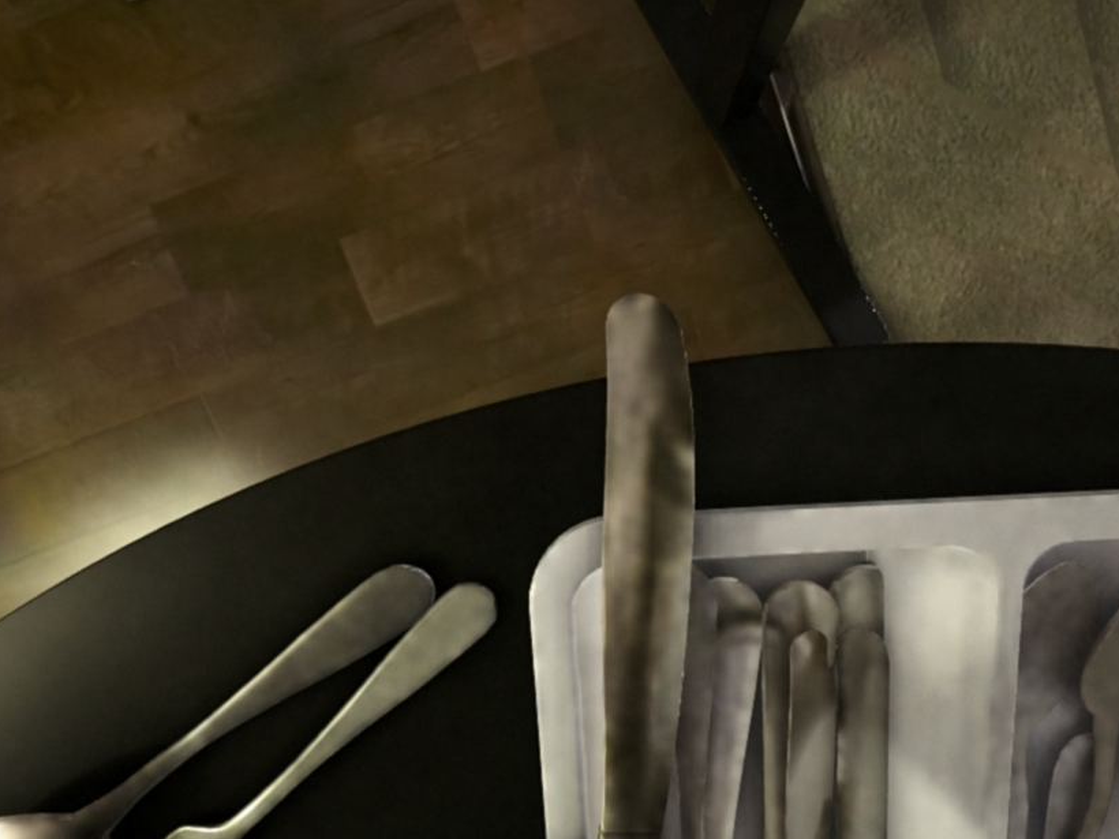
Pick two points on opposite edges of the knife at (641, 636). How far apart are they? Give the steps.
True size ≈ 1.6 cm
Endpoints: (602, 636), (686, 638)
Size in pixels = √((686 − 602)² + (638 − 636)²) = 84 px
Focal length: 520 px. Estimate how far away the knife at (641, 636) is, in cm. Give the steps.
Depth = focal length × true size ÷ size in pixels = 520 × 1.6 ÷ 84 = 9.9 cm
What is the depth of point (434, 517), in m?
0.150
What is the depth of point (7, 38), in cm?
79.8
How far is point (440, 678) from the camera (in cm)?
15.7
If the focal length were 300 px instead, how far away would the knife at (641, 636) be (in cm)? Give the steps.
Depth = focal length × true size ÷ size in pixels = 300 × 1.6 ÷ 84 = 5.7 cm
